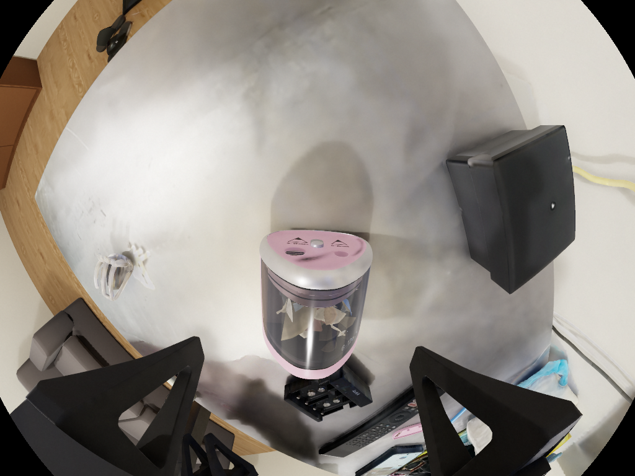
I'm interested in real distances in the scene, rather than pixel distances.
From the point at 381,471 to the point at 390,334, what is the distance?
42.3cm

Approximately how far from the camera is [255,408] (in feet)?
0.857

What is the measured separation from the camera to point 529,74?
12.6 cm

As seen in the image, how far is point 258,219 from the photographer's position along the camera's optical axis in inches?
7.21

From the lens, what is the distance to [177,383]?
3.10 inches

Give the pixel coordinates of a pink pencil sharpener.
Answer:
(312, 261)

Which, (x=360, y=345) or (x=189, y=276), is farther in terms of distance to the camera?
(x=360, y=345)

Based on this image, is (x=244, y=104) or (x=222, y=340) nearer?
(x=244, y=104)

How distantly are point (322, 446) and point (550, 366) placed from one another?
42.0cm

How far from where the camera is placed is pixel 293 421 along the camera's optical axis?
27.3 centimetres

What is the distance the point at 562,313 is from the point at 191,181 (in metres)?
0.517

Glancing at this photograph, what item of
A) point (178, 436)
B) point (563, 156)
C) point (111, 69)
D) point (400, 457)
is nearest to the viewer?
point (178, 436)

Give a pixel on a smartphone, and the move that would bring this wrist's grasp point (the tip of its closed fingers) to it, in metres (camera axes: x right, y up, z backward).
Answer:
[377,465], offset (0.123, -0.391, -0.222)

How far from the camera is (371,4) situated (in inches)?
5.06

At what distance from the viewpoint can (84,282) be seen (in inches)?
7.83

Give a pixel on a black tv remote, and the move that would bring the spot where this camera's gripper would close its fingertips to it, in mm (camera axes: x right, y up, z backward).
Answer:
(391, 419), offset (104, -191, -156)

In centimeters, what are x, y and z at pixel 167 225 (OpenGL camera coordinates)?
(-12.8, 1.0, -18.2)

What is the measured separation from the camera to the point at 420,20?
0.434 feet

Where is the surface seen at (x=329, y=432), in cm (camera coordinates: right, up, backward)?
(1.8, -29.2, -28.7)

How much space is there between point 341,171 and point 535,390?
52.1 centimetres

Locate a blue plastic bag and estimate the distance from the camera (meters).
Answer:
(560, 364), 0.230 meters

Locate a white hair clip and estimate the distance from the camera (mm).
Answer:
[116,274], 178 mm
